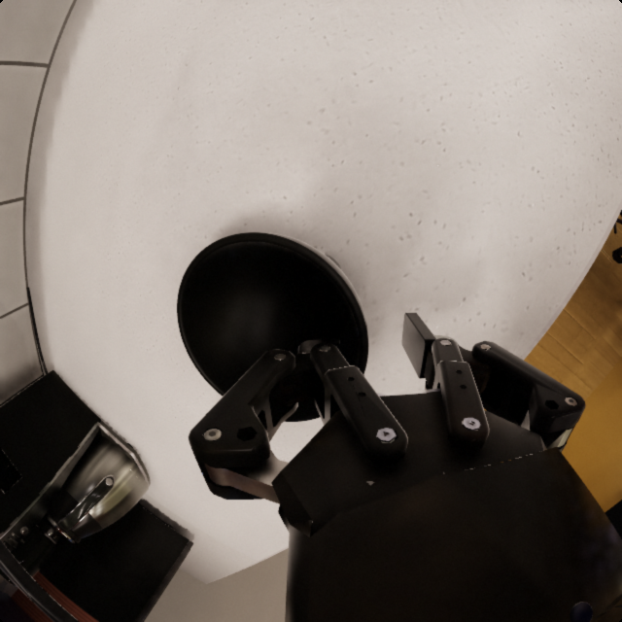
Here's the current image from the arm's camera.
Find the depth of the point at (354, 479).
[A] 3.1 cm
[B] 13.9 cm
[C] 6.6 cm
[D] 1.5 cm
Answer: [C]
Find the depth of the point at (90, 266).
[A] 60.2 cm
[B] 28.4 cm
Answer: [B]
Find the depth of the point at (444, 58).
[A] 8.5 cm
[B] 12.8 cm
Answer: [B]
Find the depth of the point at (52, 211).
[A] 15.3 cm
[B] 8.5 cm
[C] 50.1 cm
[D] 27.7 cm
Answer: [D]
Find the depth of the point at (590, 429).
[A] 56.7 cm
[B] 99.8 cm
Answer: [B]
Find the depth of the point at (272, 537).
[A] 89.9 cm
[B] 41.0 cm
Answer: [B]
